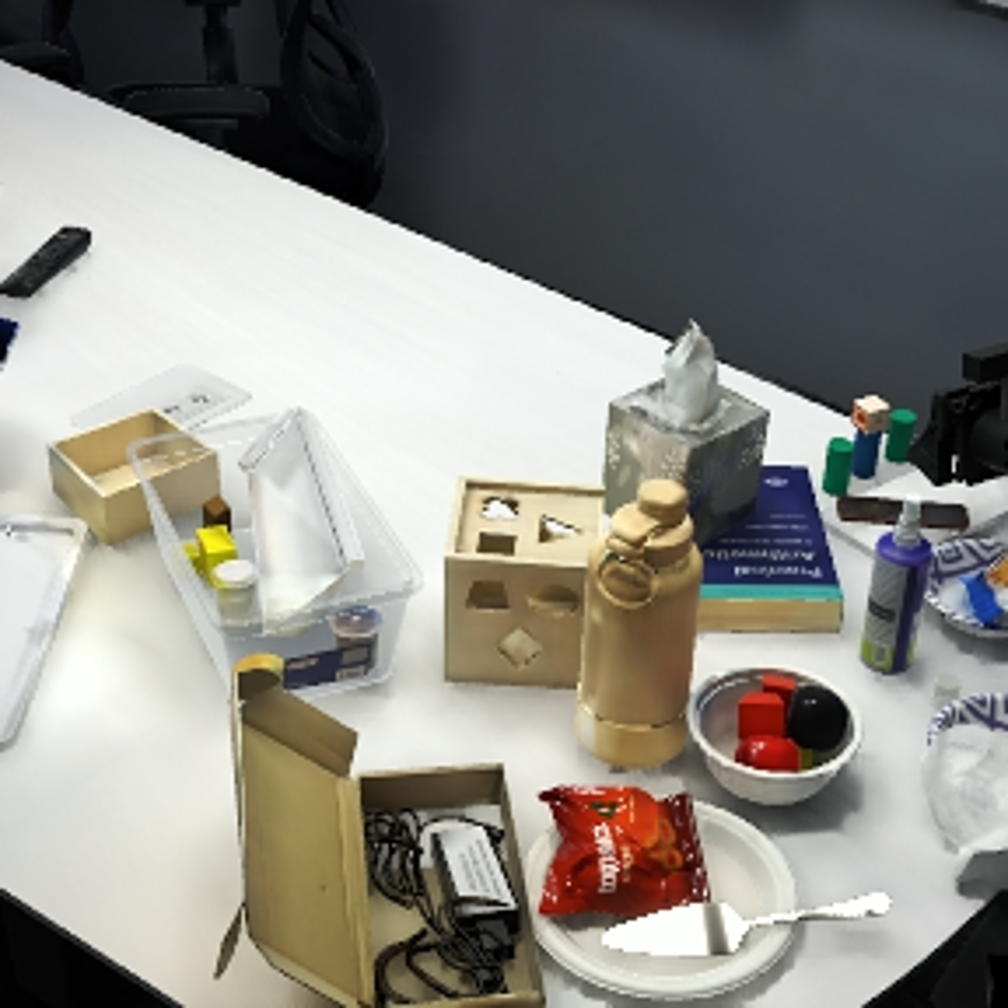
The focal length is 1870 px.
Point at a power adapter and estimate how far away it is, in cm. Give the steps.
Position in the image: (470, 852)
Opposite edges: (441, 890), (506, 875)
Size in the image = √((506 - 441)² + (890 - 875)²) = 67 px
Physical size ≈ 5.3 cm
Depth = focal length × physical size / size in the image = 1870 × 5.3 / 67 = 147.9 cm
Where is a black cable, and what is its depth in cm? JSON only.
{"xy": [400, 845], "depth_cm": 151.3}
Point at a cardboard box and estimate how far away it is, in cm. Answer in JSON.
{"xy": [288, 754], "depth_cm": 152.0}
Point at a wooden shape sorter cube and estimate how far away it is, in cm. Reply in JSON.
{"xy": [512, 614], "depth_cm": 168.7}
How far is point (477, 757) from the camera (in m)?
1.647
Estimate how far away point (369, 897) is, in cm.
149.5
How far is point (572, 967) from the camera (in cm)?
142.8
